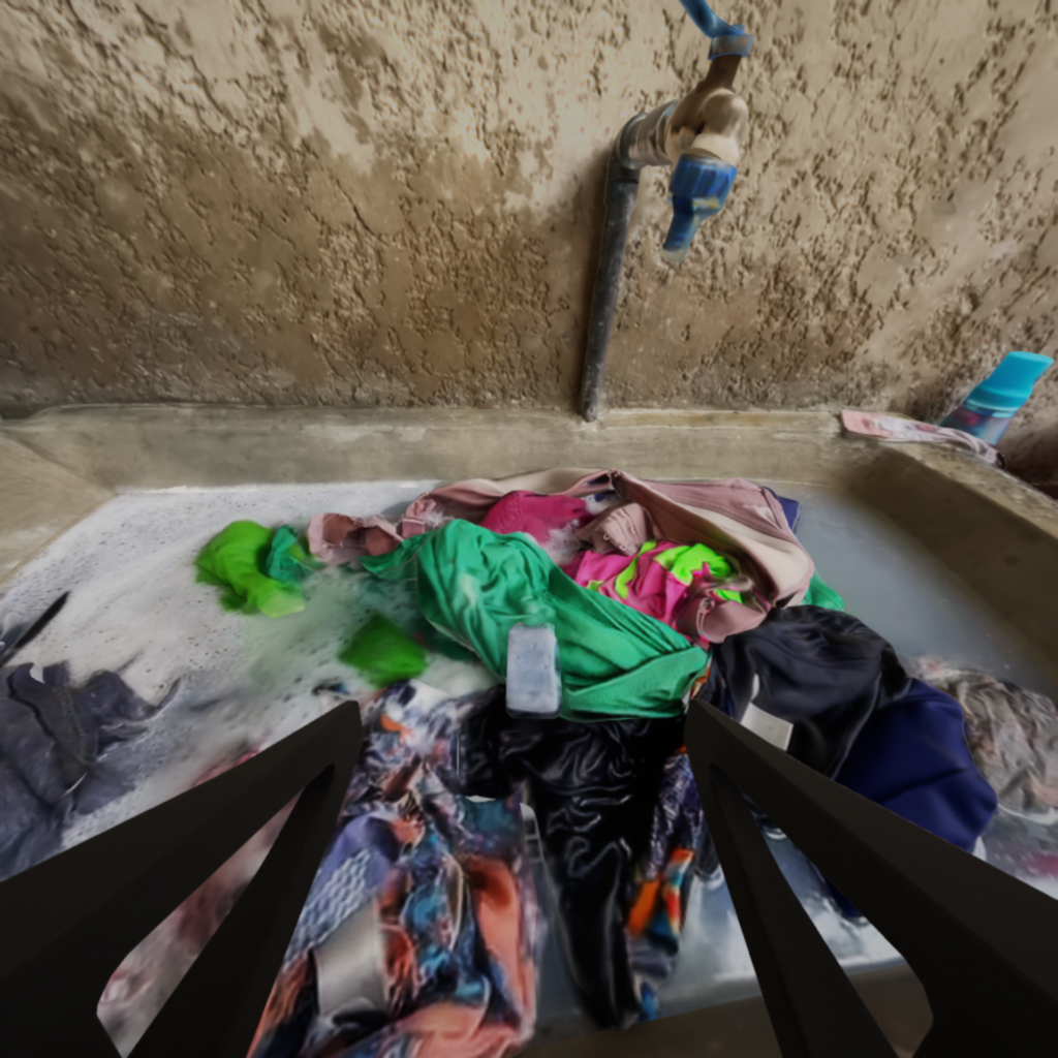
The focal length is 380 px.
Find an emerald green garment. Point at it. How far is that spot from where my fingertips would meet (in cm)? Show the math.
Where the fingertips would meet: pixel (522, 717), depth ≈ 10.5 cm
Emerald green garment: pixel (638, 657), depth ≈ 25.3 cm
Ahead = object depth - fingertip depth = 25.3 - 10.5 = 14.8 cm
Right of the fingertips ≈ 7.4 cm
Down from the fingertips ≈ 3.4 cm
Distance = sqrt(ahead^2 + right^2 + down^2) = sqrt(14.8^2 + 7.4^2 + 3.4^2) = 16.9 cm
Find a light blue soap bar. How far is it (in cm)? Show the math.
Location: (534, 650)
Edges: (534, 624), (534, 718)
Size in the image = 718 - 624 = 94 px
Actual size ≈ 5.9 cm
Distance from the camera = focal length * actual size / size in the image = 380 * 5.9 / 94 = 23.9 cm
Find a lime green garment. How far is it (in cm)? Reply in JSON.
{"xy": [259, 586], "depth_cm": 34.2}
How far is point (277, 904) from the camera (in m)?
0.074
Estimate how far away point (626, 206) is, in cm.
33.5
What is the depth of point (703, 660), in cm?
25.3
